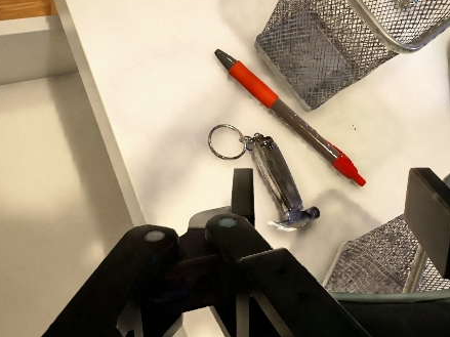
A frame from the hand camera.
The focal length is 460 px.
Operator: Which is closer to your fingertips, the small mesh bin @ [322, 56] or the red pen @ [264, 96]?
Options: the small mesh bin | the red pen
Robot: the red pen
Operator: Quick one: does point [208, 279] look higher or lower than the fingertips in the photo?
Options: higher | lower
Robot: lower
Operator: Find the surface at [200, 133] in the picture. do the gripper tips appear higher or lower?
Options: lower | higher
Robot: lower
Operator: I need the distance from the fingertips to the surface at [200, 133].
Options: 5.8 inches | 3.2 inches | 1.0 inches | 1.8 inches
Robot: 5.8 inches
